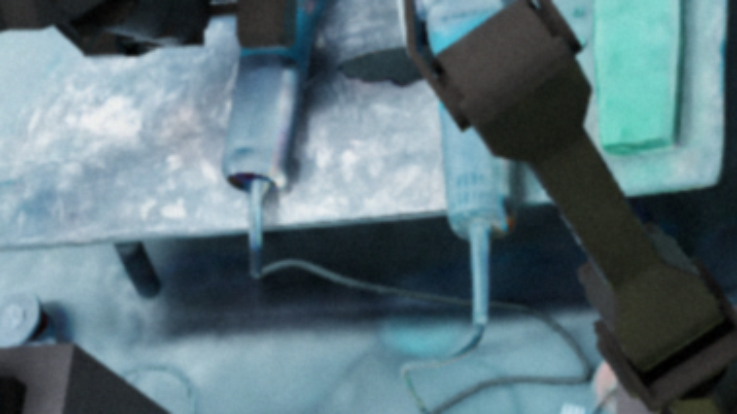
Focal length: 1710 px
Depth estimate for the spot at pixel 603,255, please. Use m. Approx. 1.09 m.
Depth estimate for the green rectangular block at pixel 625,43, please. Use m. Approx. 1.37 m.
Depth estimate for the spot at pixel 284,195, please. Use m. Approx. 1.47 m.
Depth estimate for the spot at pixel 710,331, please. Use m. Approx. 1.19 m.
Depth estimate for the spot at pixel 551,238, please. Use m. Approx. 1.78 m.
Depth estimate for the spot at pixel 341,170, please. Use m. Approx. 1.46 m.
